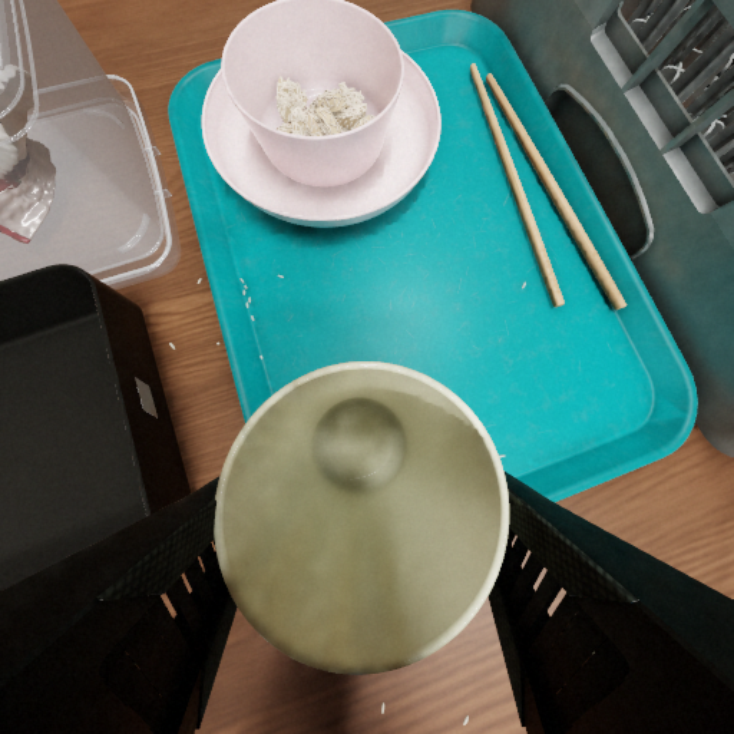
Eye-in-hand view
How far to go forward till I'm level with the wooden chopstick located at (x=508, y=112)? About 215 millimetres.
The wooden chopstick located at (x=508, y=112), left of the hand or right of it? Right.
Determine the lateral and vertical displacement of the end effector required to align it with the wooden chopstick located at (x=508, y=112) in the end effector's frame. Right: 130 millimetres, then up: 195 millimetres.
